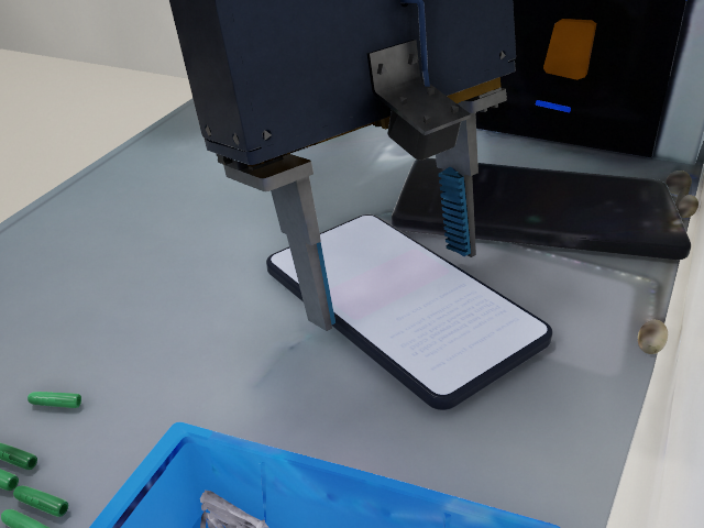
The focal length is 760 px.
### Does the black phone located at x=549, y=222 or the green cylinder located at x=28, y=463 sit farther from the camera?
The black phone

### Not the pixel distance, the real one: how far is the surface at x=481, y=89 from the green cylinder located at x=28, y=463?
Approx. 27.4 centimeters

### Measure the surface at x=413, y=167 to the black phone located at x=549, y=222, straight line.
Approx. 10.6 centimeters

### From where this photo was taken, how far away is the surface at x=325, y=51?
Approx. 32.1 centimeters

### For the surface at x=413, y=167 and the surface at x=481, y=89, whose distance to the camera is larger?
The surface at x=413, y=167

